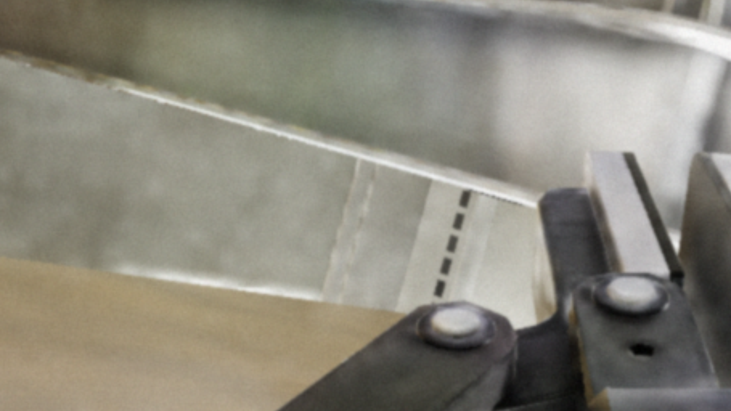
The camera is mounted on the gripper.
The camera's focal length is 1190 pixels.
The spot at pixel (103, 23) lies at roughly 17.4 inches from the camera.
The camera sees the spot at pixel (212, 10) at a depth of 15.3 inches.
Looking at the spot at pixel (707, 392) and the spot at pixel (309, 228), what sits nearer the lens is the spot at pixel (707, 392).
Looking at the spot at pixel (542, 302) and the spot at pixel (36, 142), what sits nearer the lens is the spot at pixel (542, 302).
